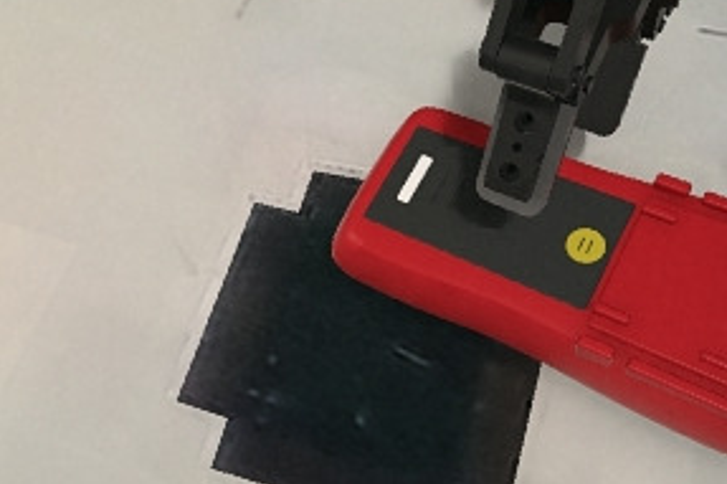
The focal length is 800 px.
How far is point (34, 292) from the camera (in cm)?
40.9
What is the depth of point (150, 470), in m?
0.355
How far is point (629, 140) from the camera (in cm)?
37.8
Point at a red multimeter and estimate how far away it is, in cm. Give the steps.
Position in the image: (619, 272)
Opposite edges: (544, 362), (624, 175)
Apparent size = sqrt((624 - 544)**2 + (362 - 175)**2) = 203 px
True size ~ 8.3 cm
Distance from the camera = focal length * true size / apparent size = 800 * 8.3 / 203 = 32.7 cm
